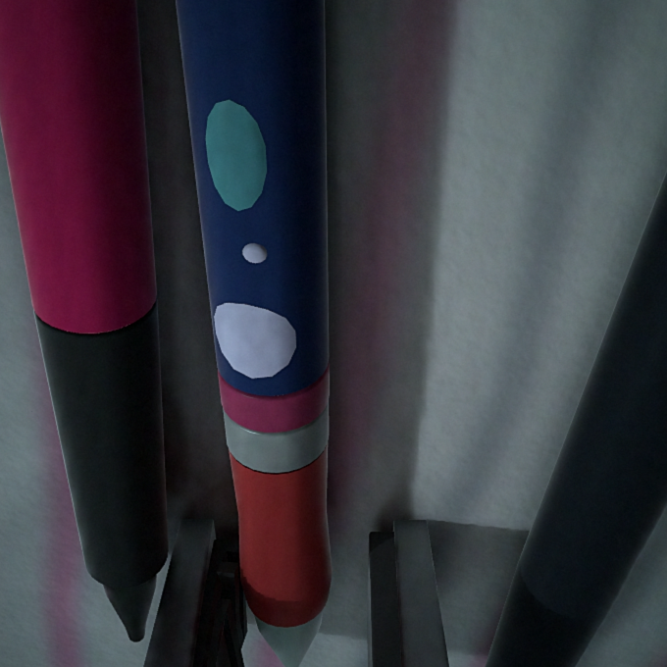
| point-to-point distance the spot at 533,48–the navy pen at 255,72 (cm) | 2.4 |
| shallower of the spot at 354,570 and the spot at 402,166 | spot at 402,166 |
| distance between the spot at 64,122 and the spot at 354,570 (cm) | 7.1 |
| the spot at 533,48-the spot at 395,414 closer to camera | spot at 533,48 |
